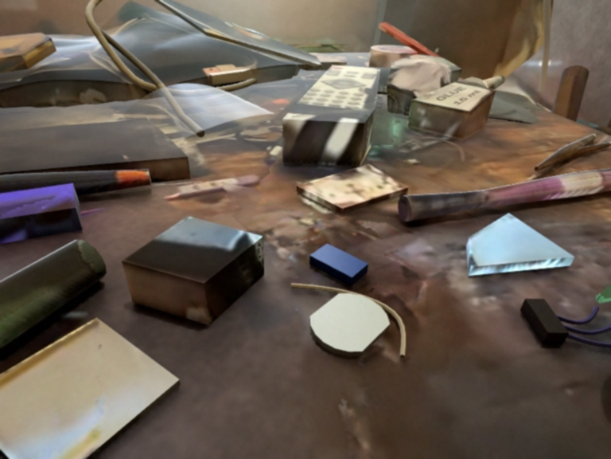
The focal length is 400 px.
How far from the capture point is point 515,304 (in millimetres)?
131

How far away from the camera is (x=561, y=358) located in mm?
113

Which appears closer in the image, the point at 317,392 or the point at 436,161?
the point at 317,392

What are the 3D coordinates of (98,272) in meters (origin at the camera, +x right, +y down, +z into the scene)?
(-0.065, 0.014, 0.127)

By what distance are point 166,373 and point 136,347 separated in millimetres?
13

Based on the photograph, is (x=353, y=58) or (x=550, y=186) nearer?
(x=550, y=186)

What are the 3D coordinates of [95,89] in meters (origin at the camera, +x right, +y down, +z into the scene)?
(-0.146, -0.097, 0.280)

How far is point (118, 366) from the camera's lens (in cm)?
10.3

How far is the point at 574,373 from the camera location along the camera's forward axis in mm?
109

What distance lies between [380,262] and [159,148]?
124 mm

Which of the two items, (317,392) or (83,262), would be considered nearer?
(317,392)

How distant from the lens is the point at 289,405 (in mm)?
98

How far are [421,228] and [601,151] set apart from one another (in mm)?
167

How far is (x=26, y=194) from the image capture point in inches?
6.30

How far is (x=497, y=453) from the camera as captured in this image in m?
0.09

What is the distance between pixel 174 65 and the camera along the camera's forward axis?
0.32 metres

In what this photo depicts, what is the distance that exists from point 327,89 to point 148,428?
222 mm
